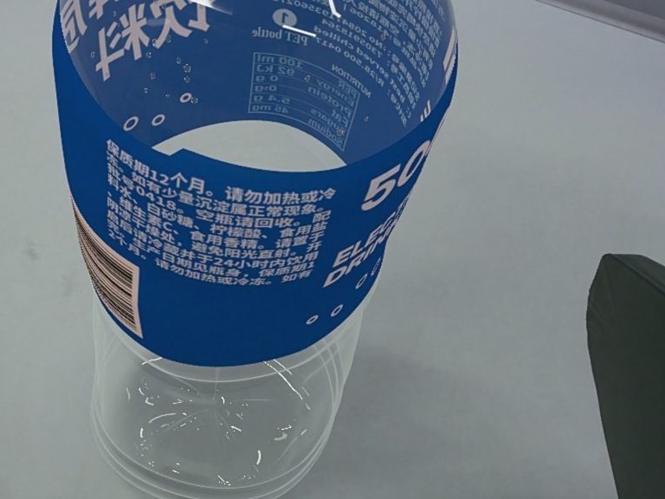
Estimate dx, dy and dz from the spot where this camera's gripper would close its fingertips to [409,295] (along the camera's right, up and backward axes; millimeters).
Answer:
(30, -16, -186)

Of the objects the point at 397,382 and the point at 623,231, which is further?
the point at 623,231

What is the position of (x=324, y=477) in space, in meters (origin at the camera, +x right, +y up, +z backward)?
(-0.002, -0.064, -0.293)

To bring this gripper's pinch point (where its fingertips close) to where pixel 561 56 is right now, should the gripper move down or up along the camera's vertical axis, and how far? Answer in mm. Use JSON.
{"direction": "up", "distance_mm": 68}

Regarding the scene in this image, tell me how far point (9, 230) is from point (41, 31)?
8.2cm

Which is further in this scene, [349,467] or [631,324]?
[349,467]

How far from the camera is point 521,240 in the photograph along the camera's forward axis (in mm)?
339

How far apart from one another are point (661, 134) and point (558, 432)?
0.394 feet

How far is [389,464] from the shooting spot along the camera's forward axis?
0.297 meters

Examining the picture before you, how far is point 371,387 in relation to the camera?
12.13 inches

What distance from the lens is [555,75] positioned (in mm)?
375

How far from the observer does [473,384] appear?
31.2 centimetres

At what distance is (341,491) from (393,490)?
0.015 meters

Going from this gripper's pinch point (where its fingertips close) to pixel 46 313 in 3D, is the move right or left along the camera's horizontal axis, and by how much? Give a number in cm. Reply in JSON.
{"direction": "left", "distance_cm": 8.0}

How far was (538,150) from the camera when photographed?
14.07 inches

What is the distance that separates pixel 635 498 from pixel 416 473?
170mm

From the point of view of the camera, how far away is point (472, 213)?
34.2 centimetres

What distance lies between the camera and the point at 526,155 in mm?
356

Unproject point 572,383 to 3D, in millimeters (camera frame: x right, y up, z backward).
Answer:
(72, -40, -315)

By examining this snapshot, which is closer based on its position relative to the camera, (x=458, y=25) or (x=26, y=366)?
(x=26, y=366)

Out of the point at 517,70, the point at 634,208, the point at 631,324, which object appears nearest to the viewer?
the point at 631,324

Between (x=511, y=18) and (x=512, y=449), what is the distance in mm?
166

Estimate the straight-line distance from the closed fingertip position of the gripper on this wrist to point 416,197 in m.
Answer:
0.208

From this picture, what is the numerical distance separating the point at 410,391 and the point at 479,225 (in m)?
0.063

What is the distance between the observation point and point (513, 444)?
30.3 centimetres

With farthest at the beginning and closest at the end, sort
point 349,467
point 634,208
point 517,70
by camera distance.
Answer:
point 517,70 → point 634,208 → point 349,467

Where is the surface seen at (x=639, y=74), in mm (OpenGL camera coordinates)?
(110, 63, -378)
